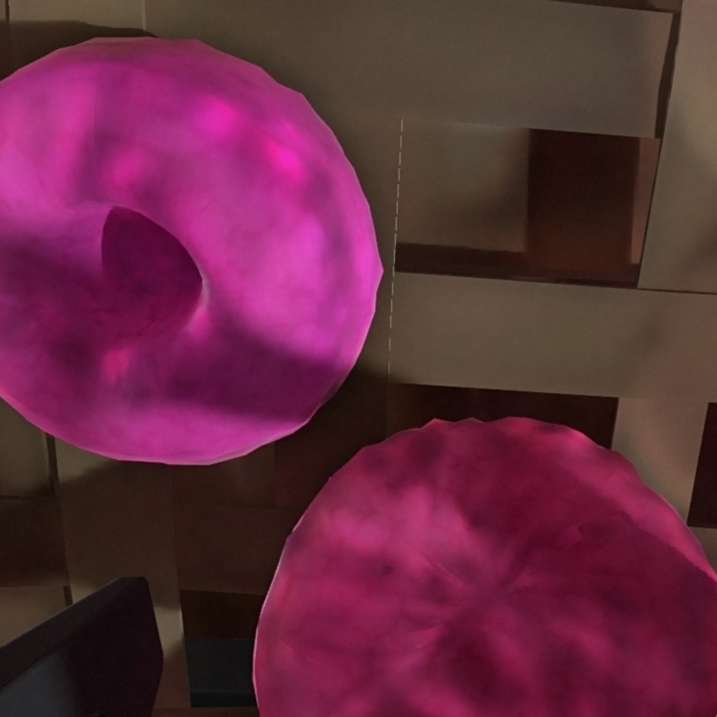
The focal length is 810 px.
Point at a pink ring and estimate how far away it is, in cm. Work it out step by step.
Position in the image: (159, 341)
Edges: (184, 39), (184, 464)
Span in pixels = 464 - 39 = 425 px
Actual span ≈ 5.3 cm
Depth = focal length * actual span / span in pixels = 810 * 5.3 / 425 = 10.1 cm
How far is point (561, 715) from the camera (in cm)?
9.7
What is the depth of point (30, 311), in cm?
9.5
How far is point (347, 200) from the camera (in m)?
0.103
